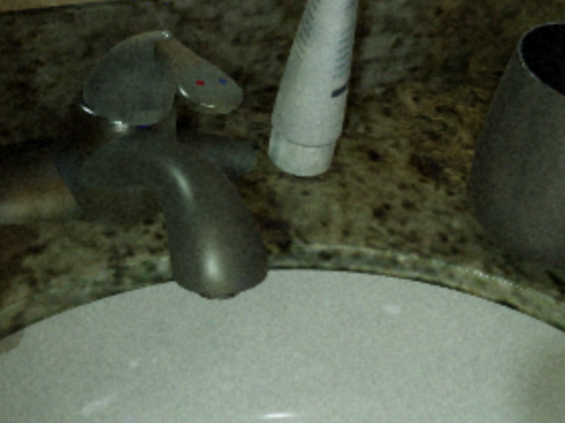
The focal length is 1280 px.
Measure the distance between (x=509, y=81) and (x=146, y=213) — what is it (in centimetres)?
19.1

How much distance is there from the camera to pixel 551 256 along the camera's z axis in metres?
0.645

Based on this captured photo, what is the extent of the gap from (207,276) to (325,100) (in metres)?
0.160

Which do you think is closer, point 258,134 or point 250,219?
point 250,219

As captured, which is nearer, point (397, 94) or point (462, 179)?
point (462, 179)

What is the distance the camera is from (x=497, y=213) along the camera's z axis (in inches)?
25.28

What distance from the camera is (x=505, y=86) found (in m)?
0.624

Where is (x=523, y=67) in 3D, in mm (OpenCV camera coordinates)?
(115, -69, 607)

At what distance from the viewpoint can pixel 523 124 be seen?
2.004 feet

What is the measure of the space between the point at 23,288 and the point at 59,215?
0.050 m

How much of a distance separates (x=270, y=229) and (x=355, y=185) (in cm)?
6.5

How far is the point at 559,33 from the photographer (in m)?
0.648

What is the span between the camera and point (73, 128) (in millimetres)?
616

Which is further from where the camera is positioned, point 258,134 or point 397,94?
point 397,94

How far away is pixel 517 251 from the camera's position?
65.2 centimetres

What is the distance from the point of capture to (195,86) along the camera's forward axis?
0.525m

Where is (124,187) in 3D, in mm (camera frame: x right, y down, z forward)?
(-73, -11, 597)

